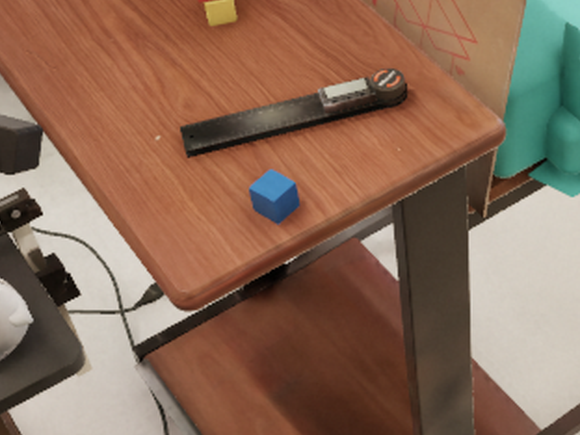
d(the angle ruler located at [391, 88], pixel [541, 138]): 0.2 m
the angle ruler located at [391, 88] observed depth: 1.1 m
the blue block located at [274, 186] depth estimate: 1.1 m
direct distance the blue block located at [274, 186]–pixel [216, 19]: 0.3 m
